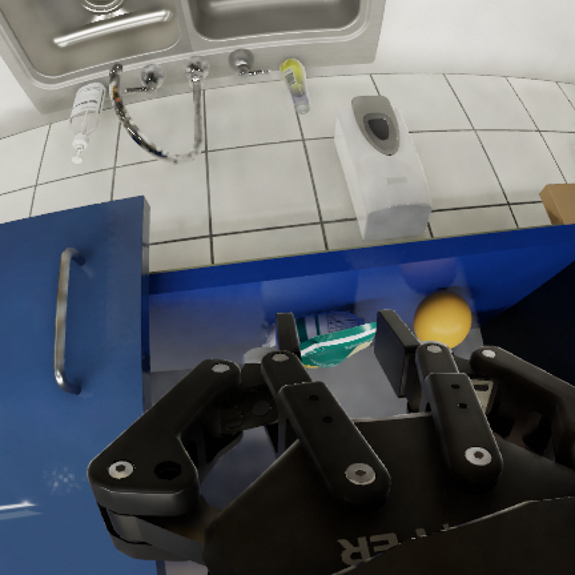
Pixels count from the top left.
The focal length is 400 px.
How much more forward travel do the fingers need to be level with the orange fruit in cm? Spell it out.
Eighteen centimetres
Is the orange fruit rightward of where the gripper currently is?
Yes
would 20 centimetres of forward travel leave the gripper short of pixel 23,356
No
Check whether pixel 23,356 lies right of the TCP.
No
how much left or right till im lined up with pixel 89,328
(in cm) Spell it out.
Sixteen centimetres left
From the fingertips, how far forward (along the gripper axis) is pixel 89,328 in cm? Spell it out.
Ten centimetres
